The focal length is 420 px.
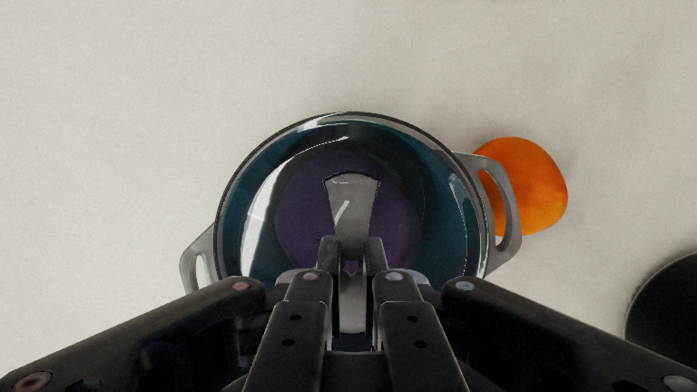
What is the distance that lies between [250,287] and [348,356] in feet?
0.119

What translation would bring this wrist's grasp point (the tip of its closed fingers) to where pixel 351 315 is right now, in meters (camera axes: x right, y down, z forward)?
(0.000, 0.022, 0.001)

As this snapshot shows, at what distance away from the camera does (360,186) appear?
0.156 m

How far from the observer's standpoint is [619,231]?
0.262 metres

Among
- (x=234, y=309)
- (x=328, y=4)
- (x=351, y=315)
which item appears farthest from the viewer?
(x=328, y=4)

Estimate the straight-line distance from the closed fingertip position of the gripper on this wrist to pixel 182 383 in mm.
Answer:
80

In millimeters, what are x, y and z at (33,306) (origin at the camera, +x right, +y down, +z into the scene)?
(-209, 73, 278)

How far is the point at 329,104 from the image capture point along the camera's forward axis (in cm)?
24.6

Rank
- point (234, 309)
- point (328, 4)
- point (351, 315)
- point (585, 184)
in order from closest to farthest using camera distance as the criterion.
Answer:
point (234, 309)
point (351, 315)
point (328, 4)
point (585, 184)

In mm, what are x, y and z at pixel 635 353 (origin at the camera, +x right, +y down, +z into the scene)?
(56, 31, 81)

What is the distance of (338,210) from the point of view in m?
0.154

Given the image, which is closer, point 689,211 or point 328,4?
point 328,4

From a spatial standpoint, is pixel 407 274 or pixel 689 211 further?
pixel 689 211

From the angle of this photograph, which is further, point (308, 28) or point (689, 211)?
point (689, 211)

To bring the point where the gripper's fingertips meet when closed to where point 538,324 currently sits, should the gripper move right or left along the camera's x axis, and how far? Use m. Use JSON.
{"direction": "right", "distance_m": 0.040}

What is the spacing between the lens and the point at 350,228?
153 mm

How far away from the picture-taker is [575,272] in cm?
26.9

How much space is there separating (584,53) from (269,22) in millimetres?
180

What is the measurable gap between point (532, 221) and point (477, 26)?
0.113 meters

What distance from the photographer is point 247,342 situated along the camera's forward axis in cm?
10.8

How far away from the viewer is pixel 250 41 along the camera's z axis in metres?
0.238

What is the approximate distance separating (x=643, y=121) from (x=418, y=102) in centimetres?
13.3

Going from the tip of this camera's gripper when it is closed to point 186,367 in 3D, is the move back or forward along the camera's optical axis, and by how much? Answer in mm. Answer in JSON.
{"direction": "back", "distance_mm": 67}

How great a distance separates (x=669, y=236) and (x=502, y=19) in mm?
172

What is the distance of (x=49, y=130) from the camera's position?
0.824 feet

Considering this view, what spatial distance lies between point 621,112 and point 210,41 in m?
0.242

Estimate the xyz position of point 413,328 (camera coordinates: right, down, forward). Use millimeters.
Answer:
(13, 26, 83)
